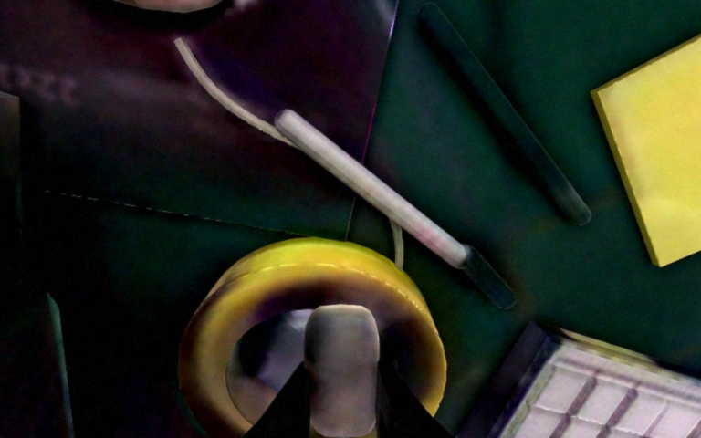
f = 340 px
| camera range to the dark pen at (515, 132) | 109 mm |
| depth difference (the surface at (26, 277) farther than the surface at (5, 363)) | 26 mm |
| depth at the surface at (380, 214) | 125 mm |
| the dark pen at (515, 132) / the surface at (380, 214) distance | 53 mm |
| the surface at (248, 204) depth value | 120 mm |
